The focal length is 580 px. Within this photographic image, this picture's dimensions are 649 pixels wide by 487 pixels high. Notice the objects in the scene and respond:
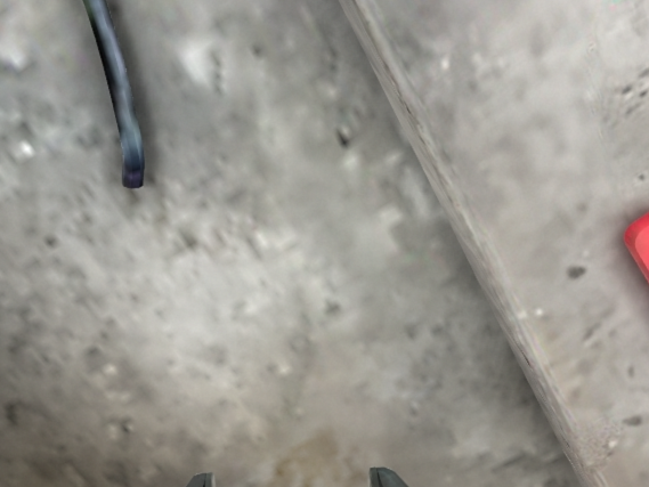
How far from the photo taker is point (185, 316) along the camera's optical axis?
7.65 inches

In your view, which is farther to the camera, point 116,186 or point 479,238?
point 116,186

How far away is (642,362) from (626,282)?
0.027 metres

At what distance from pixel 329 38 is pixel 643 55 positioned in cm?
8.0

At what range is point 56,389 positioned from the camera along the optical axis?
198 mm

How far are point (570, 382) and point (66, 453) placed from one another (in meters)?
0.176

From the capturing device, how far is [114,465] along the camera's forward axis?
0.690 feet

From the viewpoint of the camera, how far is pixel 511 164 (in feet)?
0.489

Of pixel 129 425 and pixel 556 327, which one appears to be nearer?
pixel 556 327

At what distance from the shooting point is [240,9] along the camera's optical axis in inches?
6.58

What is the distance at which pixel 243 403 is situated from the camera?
8.16 inches

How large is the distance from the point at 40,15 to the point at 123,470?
0.158 m

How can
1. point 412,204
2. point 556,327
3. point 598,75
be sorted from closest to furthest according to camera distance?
1. point 598,75
2. point 556,327
3. point 412,204

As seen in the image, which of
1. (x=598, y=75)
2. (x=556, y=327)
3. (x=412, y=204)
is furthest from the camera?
(x=412, y=204)

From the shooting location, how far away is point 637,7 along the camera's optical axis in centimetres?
14.0

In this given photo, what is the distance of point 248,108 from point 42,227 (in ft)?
0.247

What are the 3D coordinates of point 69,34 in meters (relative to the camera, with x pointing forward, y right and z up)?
(0.164, -0.073, 0.059)

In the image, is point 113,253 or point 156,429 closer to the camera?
point 113,253

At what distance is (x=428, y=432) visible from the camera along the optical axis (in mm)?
219

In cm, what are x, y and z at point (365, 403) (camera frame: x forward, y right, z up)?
(21.2, 1.5, -5.9)

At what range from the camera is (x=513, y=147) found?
0.484 ft

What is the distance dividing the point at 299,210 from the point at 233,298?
0.123 feet

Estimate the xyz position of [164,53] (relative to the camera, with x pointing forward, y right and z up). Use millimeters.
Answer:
(168, -46, 54)
